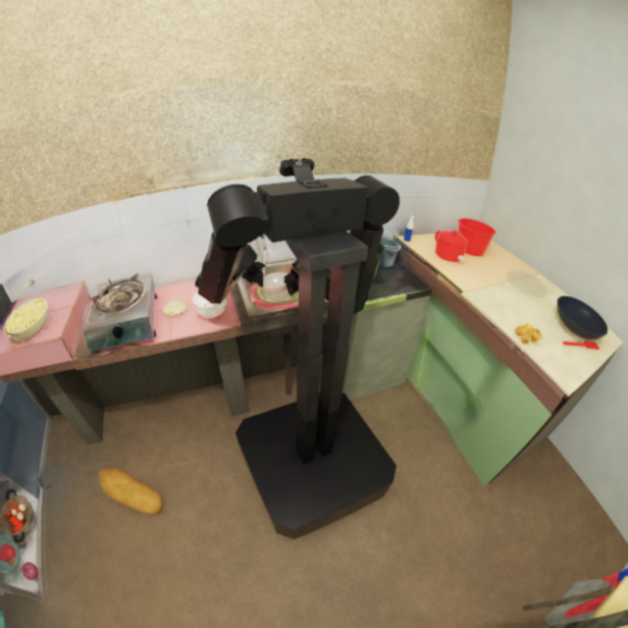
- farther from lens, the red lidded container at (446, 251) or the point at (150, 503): red lidded container at (446, 251)
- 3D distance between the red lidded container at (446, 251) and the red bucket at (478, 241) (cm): 24.3
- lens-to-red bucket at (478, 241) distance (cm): 157.4
